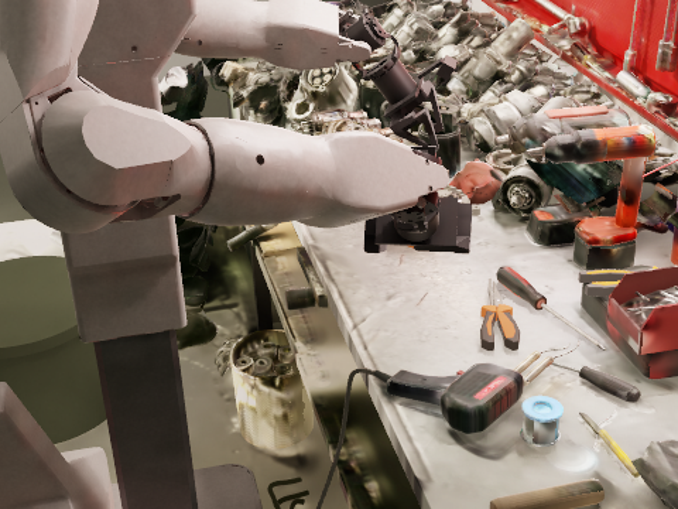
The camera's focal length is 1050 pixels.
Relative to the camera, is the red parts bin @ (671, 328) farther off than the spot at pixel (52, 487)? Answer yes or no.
no
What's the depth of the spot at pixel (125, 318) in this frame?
approximately 151 centimetres
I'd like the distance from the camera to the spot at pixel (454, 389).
approximately 133 centimetres
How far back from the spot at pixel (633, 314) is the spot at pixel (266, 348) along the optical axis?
approximately 113 centimetres
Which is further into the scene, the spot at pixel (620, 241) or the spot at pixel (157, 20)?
the spot at pixel (620, 241)
